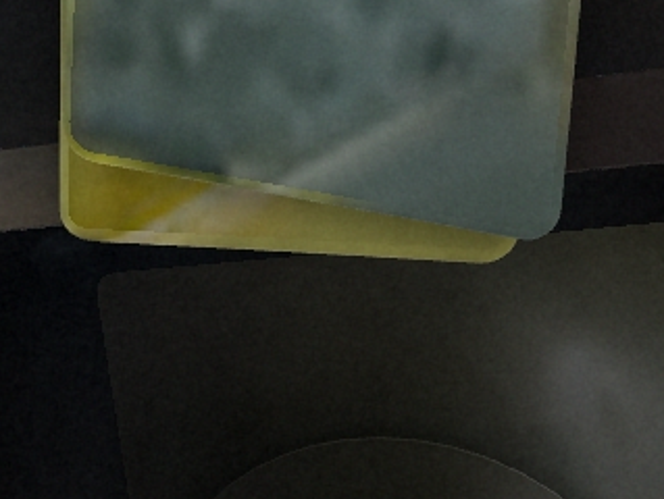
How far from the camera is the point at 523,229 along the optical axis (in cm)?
12.0

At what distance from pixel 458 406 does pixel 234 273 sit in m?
0.100

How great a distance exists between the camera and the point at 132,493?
317 mm

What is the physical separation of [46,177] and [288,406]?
177mm

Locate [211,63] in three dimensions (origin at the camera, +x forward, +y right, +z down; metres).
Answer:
(0.116, -0.020, -0.030)

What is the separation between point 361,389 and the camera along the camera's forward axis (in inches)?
11.73

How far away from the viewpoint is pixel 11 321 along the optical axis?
0.285 m

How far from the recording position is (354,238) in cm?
12.9

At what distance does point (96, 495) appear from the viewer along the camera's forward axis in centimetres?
31.5

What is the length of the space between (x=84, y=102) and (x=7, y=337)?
0.193m

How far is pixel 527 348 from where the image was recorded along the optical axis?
289 millimetres

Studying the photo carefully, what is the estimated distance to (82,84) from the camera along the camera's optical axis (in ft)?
0.389

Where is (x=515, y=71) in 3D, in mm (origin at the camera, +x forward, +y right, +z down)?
(114, 28, -28)

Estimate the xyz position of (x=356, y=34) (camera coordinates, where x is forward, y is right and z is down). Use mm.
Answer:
(114, 4, -34)

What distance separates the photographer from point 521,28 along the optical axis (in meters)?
0.112
